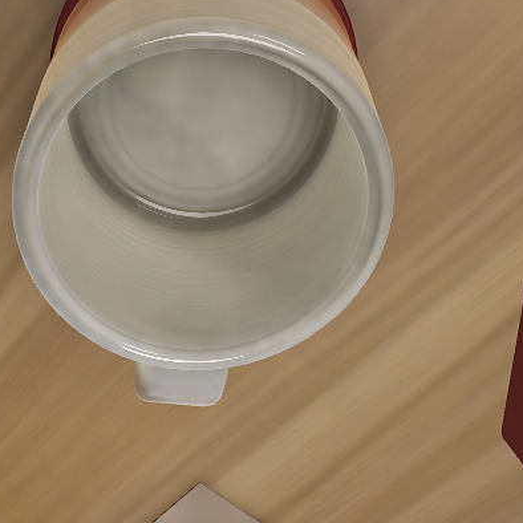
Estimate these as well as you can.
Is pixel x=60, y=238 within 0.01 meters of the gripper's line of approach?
No
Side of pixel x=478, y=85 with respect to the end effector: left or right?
Right
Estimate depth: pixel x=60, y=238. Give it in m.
0.149 meters
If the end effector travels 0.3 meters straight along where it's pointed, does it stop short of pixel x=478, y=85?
No
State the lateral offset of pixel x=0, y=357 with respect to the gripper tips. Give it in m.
0.071 meters left
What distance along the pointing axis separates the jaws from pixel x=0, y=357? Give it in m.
0.141 meters
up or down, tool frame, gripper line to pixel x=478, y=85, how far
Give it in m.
0.024 meters up
